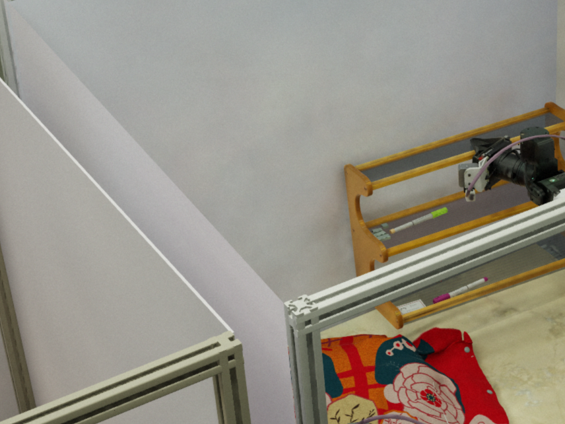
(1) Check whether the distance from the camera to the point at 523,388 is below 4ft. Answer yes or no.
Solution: No.
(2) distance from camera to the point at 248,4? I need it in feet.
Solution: It's 9.1ft away.
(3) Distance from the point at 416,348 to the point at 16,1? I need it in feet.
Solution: Best guess: 3.6ft.
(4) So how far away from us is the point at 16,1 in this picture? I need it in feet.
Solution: Close to 8.3ft.
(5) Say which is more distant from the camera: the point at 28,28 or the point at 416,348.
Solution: The point at 416,348 sits farther back.
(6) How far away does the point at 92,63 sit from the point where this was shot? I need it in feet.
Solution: Estimated at 8.7ft.
